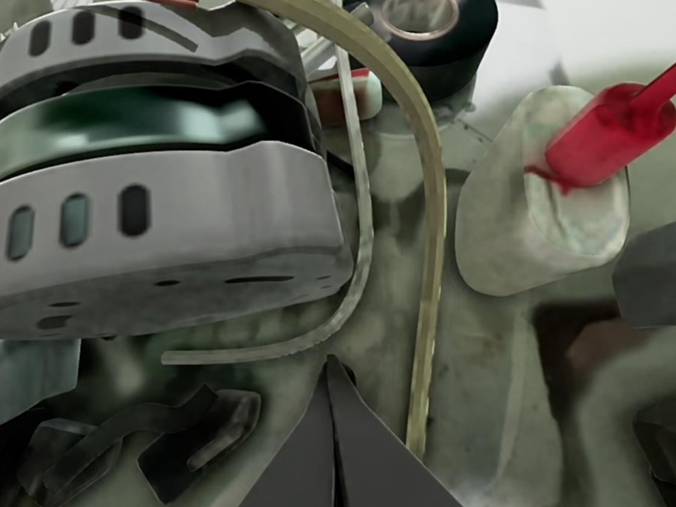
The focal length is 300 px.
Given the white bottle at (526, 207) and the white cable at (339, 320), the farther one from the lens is the white cable.
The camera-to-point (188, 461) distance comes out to 9 cm.
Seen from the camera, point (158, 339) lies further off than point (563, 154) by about 5 cm.
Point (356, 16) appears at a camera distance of 13 cm.
